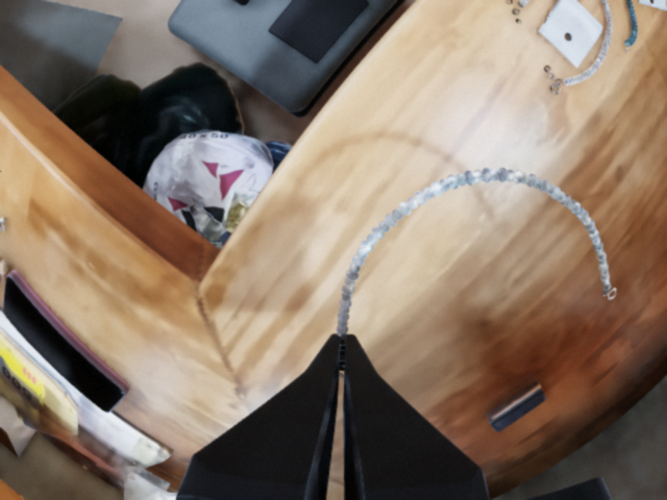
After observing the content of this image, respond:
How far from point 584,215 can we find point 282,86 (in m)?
0.749

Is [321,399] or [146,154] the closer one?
[321,399]

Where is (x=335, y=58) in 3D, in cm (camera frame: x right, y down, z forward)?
(0.4, -44.9, 67.5)

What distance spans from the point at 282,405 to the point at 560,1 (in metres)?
0.206

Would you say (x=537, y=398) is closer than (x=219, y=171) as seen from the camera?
Yes

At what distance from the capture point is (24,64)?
1.682 ft

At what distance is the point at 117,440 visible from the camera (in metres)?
0.277

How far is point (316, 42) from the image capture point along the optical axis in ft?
2.116

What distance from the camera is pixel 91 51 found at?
74.9 centimetres

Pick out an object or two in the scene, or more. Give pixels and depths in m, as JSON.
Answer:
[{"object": "white tag", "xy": [556, 24], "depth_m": 0.109}, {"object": "small dark block", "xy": [524, 398], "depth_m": 0.204}, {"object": "yellow package", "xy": [34, 406], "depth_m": 0.238}, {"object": "grey bead bracelet", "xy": [545, 184], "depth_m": 0.081}, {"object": "black phone", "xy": [81, 376], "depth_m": 0.231}]

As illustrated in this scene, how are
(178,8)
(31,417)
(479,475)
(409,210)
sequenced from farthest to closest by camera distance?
(178,8) → (31,417) → (409,210) → (479,475)

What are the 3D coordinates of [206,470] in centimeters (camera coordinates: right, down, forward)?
(-1.9, 3.3, 3.8)

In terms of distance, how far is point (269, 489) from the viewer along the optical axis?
0.037 metres

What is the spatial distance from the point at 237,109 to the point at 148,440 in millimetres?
816

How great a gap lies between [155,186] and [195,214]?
13.0cm

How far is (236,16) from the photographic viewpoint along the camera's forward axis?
0.626m

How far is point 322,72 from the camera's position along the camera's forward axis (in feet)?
2.259

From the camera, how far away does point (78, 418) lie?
27.1 centimetres
